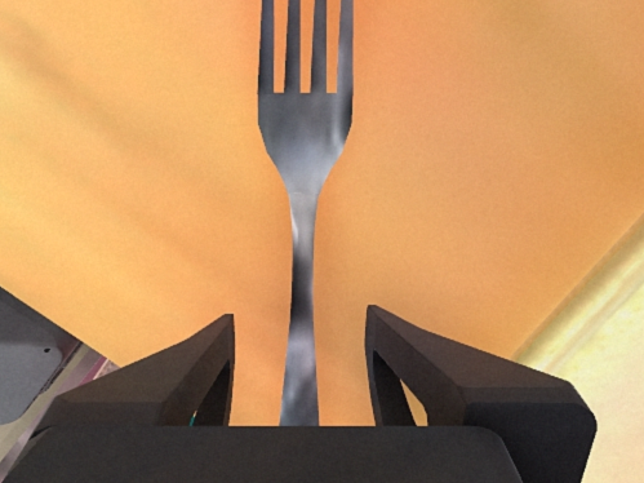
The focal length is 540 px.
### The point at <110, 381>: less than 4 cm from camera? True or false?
false

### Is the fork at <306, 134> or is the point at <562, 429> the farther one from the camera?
the fork at <306, 134>

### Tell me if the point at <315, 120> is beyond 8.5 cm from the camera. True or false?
true

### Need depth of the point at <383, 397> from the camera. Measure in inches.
roughly 5.5 in

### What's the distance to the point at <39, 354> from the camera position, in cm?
roughly 92.0 cm

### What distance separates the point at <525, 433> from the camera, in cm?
roughly 8.4 cm

